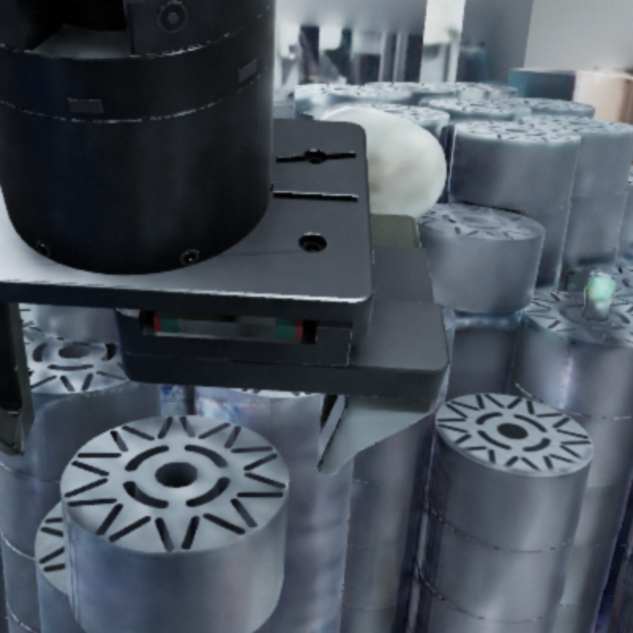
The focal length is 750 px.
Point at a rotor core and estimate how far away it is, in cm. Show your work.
Location: (136, 570)
Endpoints: (63, 538), (285, 538)
Apparent size = 285 − 63 = 222 px
Physical size ≈ 6.9 cm
Distance = focal length × physical size ÷ apparent size = 750 × 6.9 ÷ 222 = 23.3 cm
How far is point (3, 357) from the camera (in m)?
0.22
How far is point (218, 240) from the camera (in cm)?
14.7
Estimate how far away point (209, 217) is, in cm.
14.1
